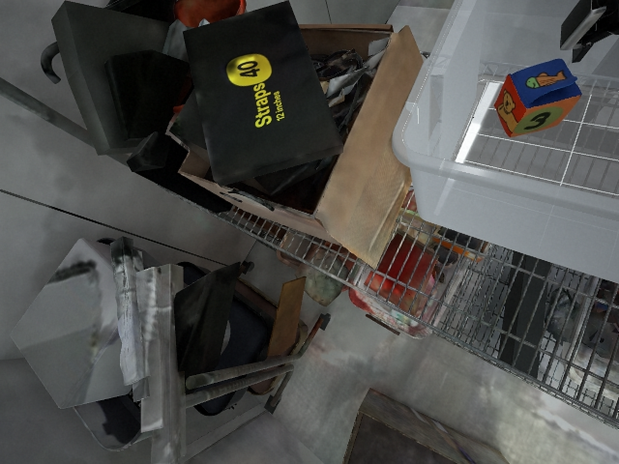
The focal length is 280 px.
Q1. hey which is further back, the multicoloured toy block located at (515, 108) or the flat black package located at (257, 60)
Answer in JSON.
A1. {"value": "multicoloured toy block"}

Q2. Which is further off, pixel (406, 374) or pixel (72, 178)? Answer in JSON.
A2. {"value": "pixel (406, 374)"}

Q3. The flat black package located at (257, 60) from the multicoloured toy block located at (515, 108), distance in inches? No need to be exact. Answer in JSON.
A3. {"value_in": 16}

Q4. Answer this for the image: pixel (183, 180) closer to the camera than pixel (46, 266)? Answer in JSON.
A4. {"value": true}

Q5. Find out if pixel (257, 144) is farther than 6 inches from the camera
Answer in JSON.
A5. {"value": true}

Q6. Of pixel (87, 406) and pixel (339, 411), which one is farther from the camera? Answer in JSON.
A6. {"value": "pixel (339, 411)"}

